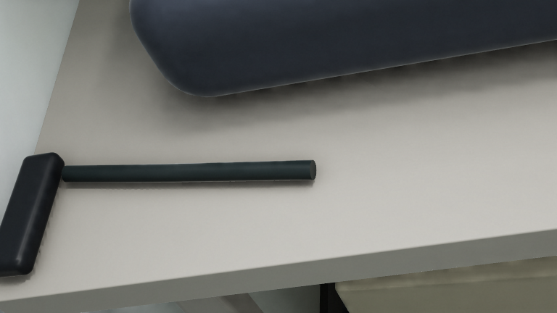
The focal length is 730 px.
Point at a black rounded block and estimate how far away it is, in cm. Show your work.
Pixel: (29, 218)
Edge pixels: (7, 276), (45, 152)
Span in the image = sqrt((45 - 7)**2 + (276 - 152)**2) = 130 px
True span ~ 7.4 cm
Depth = focal length * true span / span in the image = 730 * 7.4 / 130 = 41.6 cm
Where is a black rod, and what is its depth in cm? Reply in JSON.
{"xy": [120, 174], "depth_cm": 39.2}
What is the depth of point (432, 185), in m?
0.335
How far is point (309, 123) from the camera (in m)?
0.382
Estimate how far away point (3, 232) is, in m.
0.388
